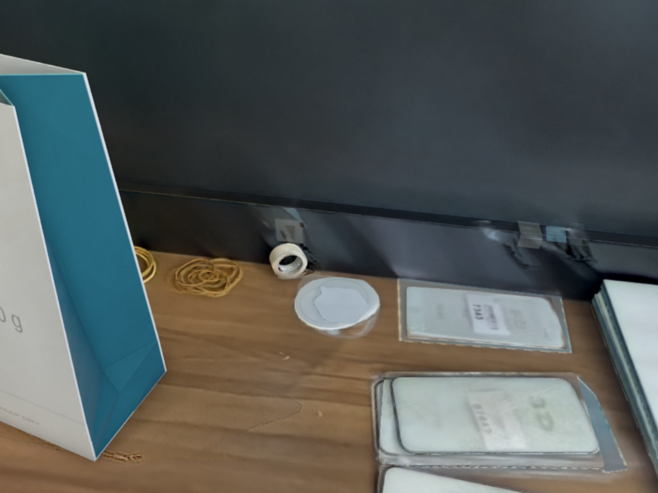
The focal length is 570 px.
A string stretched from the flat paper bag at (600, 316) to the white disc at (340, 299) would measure 22.3 cm.
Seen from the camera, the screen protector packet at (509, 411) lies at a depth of 41.0 cm.
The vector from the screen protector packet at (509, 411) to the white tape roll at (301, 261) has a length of 21.6 cm.
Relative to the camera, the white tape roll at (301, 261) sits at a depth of 51.6 cm.
